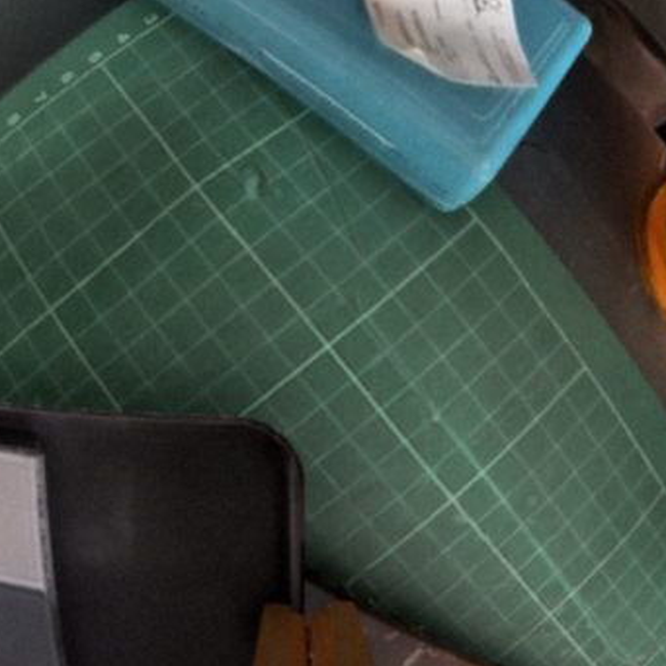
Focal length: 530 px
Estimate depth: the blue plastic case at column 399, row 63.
Around 104 mm.
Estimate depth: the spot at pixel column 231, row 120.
Around 128 mm.
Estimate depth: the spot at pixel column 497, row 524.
Around 129 mm.
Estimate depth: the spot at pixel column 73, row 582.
Around 80 mm.
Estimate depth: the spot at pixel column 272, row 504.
Around 84 mm.
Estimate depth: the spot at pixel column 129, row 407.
Around 121 mm.
